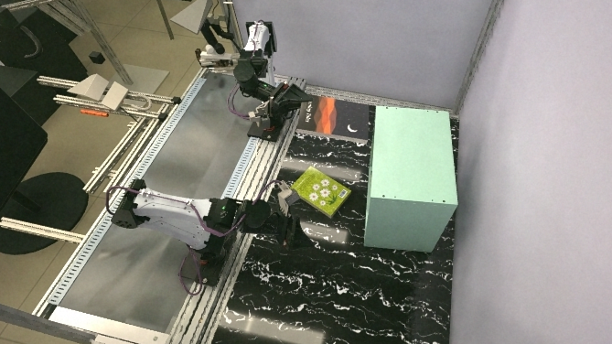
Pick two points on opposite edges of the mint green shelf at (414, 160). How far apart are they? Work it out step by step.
Real size ~ 48.4 cm
Edge pixels: (408, 250), (419, 108)
Size in the image = sqrt((419 - 408)**2 + (250 - 108)**2) = 142 px
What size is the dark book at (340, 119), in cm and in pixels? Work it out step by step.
Real size ~ 20.9 cm
Edge pixels: (300, 112), (368, 124)
Size in the image = sqrt((368 - 300)**2 + (124 - 112)**2) = 69 px
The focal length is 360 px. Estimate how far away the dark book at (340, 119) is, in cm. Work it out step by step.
Distance from the camera = focal length * real size / size in the image = 360 * 20.9 / 69 = 109.0 cm
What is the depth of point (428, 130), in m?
1.137
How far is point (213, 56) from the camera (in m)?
1.640
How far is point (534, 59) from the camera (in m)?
0.843
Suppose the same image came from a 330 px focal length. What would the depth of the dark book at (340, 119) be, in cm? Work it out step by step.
Distance from the camera = focal length * real size / size in the image = 330 * 20.9 / 69 = 100.0 cm
